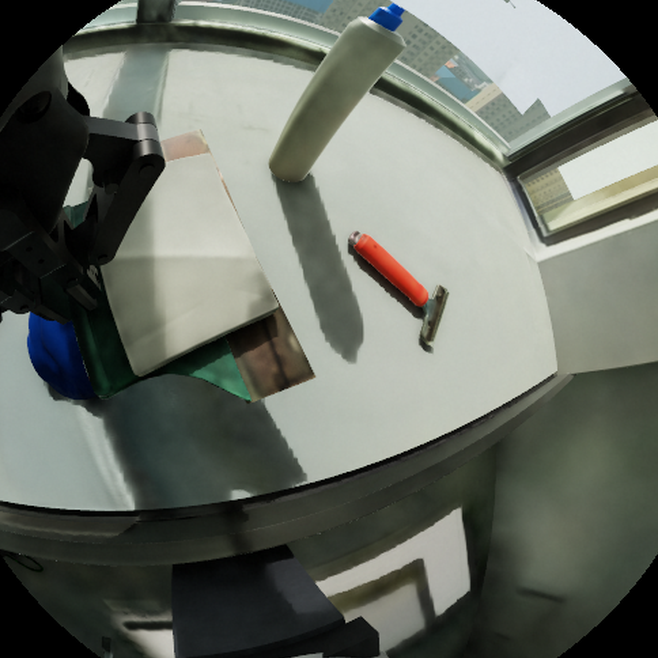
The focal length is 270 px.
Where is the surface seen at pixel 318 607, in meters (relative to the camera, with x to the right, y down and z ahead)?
(-0.009, 0.233, 0.143)

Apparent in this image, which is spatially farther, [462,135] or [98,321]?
[462,135]

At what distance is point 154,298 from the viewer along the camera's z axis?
0.12 meters

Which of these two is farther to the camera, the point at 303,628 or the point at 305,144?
the point at 305,144

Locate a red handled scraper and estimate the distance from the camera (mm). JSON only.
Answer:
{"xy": [377, 260], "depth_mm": 323}

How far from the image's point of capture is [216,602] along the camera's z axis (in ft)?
0.45

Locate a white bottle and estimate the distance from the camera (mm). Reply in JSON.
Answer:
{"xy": [291, 161], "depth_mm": 275}

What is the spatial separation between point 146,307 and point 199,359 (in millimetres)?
41

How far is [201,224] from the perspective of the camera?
142 mm

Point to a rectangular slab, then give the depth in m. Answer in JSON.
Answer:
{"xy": [166, 253], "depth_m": 0.129}

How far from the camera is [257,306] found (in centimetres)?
14.9

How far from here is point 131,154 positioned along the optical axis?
0.169 ft

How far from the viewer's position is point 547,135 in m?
0.55

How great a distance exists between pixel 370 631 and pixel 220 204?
33.0 cm

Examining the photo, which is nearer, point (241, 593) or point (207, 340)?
point (207, 340)

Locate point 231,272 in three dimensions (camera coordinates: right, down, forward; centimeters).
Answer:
(-5.5, -3.2, 14.5)

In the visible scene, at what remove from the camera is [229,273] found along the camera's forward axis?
5.68 inches

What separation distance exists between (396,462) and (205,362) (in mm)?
270

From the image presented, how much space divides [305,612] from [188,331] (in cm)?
23.9

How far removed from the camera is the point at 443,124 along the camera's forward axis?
597 mm
